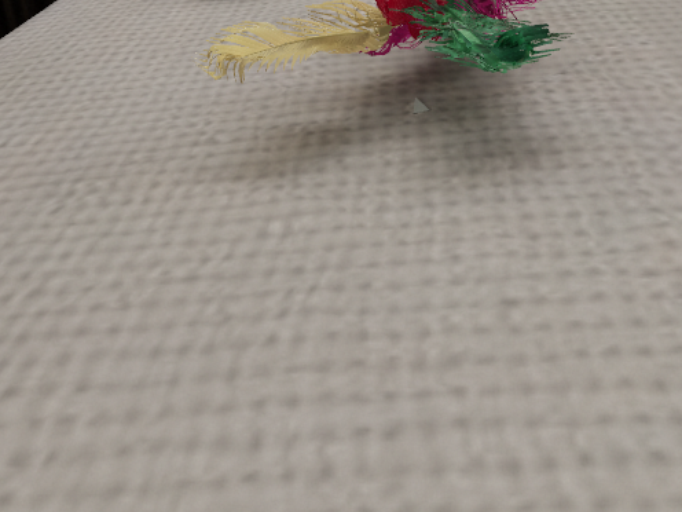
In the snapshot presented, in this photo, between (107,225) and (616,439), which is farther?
(107,225)

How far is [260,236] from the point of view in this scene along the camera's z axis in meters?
0.257

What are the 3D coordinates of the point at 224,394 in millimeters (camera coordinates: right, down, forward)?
(-29, 34, 195)

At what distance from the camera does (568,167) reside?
281mm

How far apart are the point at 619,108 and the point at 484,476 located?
0.202m

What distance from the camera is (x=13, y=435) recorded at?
18.6 centimetres

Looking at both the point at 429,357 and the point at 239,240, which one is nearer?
the point at 429,357

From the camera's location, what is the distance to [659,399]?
0.184 meters

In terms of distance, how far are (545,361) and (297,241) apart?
0.091 meters

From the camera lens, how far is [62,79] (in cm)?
40.4

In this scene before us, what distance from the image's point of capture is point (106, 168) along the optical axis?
0.309 meters

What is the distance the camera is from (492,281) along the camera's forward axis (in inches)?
8.95

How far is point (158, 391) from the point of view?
0.197m

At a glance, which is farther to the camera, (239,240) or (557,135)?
(557,135)

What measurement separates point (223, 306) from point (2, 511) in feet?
0.262

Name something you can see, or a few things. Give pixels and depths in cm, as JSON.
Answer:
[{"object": "feather shuttlecock", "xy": [472, 22], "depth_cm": 33.7}]

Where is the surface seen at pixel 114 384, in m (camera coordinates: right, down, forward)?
(-0.058, 0.033, 0.200)

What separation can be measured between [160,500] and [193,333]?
0.184ft
